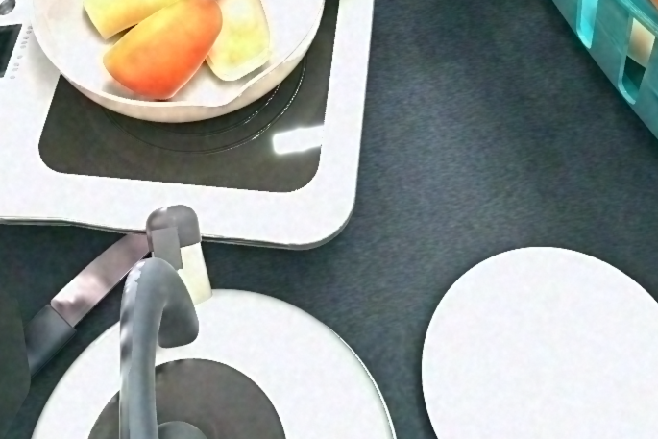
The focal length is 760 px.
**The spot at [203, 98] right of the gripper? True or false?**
False.

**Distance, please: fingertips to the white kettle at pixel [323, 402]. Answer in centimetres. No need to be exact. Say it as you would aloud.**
Sixteen centimetres.

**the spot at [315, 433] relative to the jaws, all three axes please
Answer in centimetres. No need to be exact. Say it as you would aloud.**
One centimetre to the left / eleven centimetres down / eleven centimetres forward.

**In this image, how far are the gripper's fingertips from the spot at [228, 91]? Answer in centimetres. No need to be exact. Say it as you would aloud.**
Twenty-three centimetres.

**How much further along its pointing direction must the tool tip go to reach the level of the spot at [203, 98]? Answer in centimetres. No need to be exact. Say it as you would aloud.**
Twenty-two centimetres.

